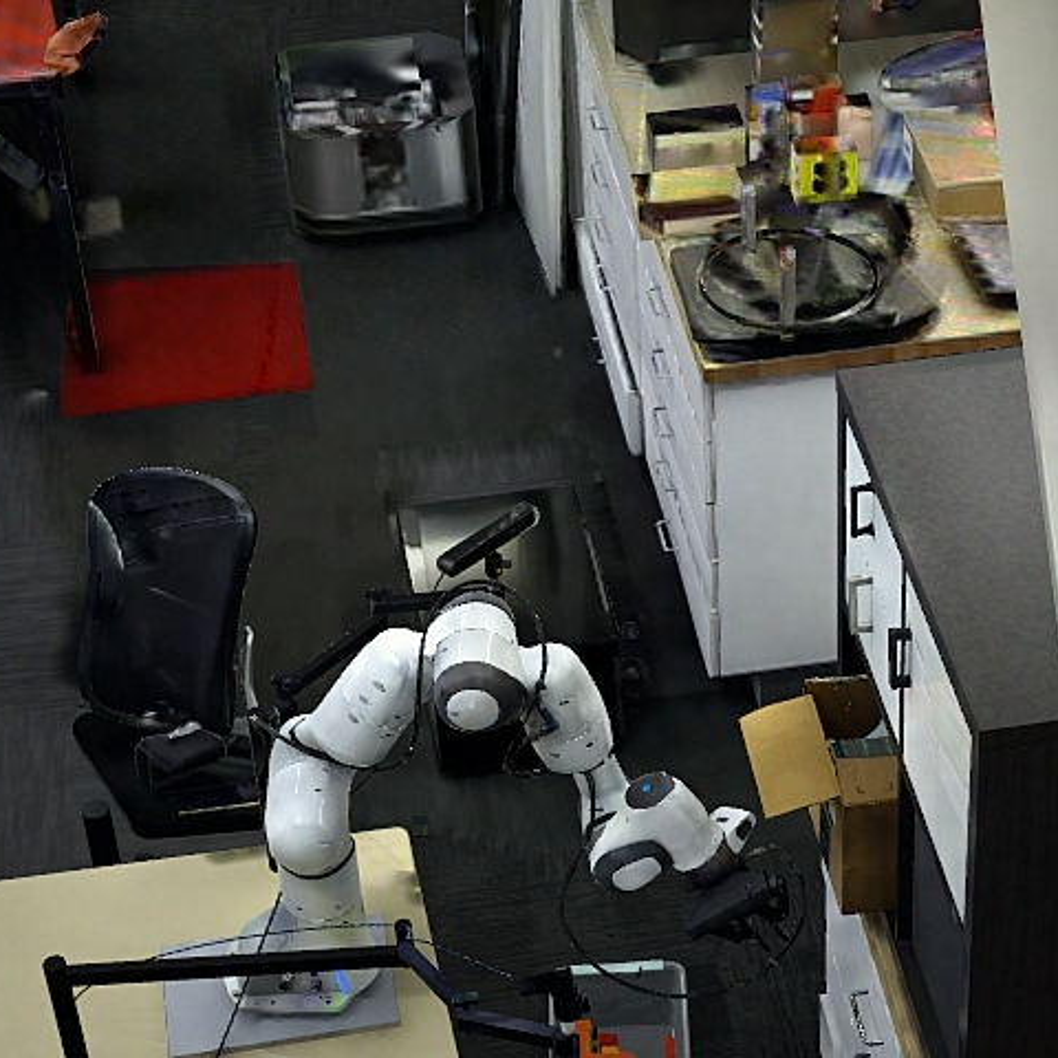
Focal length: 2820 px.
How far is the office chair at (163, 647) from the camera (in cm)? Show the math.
Real span ~ 64.0 cm
Edges: (161, 467), (167, 837)
Apparent span = sqrt((167 - 161)**2 + (837 - 467)**2) = 370 px
Distance = focal length * real span / apparent span = 2820 * 64.0 / 370 = 487.8 cm
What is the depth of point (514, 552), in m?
5.739
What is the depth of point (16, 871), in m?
5.449
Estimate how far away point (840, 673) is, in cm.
415.1
